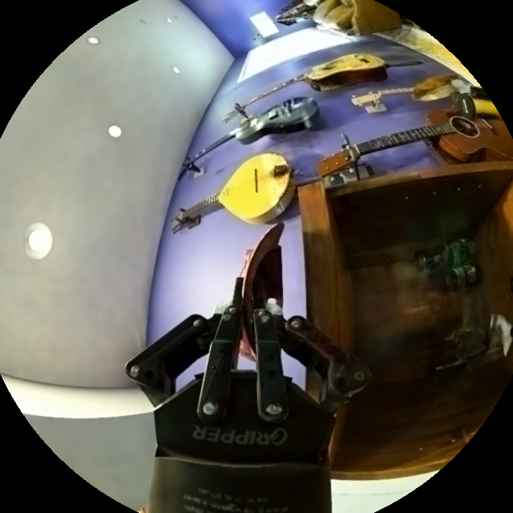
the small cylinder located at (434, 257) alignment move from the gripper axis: 38 cm right; 5 cm down.
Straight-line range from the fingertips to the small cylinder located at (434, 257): 41 cm.
